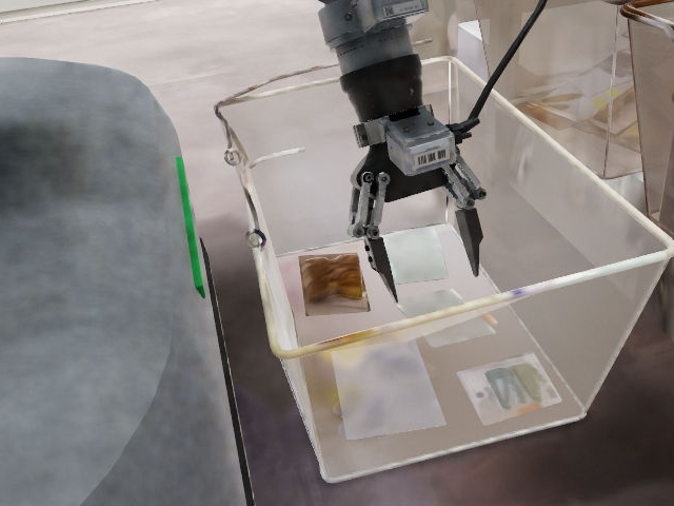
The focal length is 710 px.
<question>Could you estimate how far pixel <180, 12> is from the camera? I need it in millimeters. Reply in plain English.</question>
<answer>Its depth is about 1674 millimeters.</answer>
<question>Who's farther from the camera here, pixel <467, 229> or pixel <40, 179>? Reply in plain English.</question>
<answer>The farther one is pixel <467, 229>.</answer>
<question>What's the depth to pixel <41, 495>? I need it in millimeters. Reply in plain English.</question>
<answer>The camera is 221 millimeters from pixel <41, 495>.</answer>
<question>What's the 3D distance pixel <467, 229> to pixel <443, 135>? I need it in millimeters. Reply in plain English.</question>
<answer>Around 112 millimeters, point to point.</answer>
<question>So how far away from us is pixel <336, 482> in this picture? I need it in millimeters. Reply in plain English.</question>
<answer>It's 514 millimeters away.</answer>
